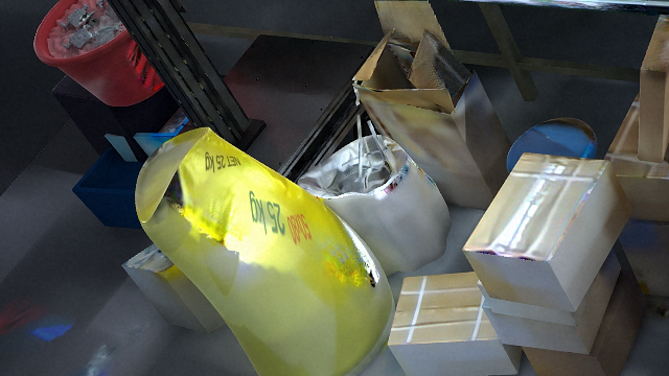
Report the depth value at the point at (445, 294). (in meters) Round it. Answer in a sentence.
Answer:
As far as I can tell, the point at (445, 294) is 4.0 metres from the camera.
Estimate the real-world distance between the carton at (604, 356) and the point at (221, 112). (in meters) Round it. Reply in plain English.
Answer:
Straight-line distance, the carton at (604, 356) to the point at (221, 112): 1.5 metres.
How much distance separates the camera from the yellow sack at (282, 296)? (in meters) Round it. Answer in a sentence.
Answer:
The distance between the lens and the yellow sack at (282, 296) is 4.0 metres.
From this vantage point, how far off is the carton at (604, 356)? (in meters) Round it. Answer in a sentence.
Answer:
From where the picture was taken, the carton at (604, 356) is about 3.6 metres away.
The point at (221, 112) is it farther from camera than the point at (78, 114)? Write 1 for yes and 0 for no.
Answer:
0
